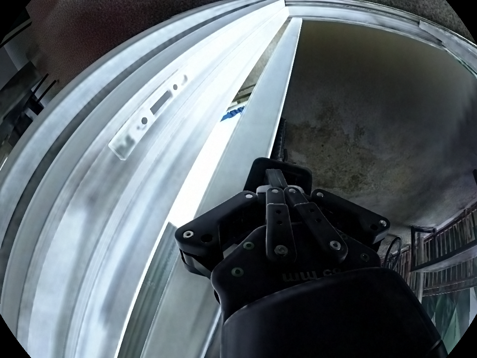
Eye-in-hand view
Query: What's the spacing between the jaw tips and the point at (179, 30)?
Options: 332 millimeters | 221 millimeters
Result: 221 millimeters
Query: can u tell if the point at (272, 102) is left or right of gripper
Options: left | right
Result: right
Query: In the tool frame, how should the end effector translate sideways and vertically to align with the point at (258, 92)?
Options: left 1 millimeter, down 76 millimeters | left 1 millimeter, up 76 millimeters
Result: left 1 millimeter, up 76 millimeters
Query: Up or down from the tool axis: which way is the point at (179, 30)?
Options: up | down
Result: up
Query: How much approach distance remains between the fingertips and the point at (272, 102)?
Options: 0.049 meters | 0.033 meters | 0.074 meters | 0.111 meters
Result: 0.111 meters
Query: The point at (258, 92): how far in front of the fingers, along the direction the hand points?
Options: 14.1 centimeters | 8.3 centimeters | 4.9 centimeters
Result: 14.1 centimeters
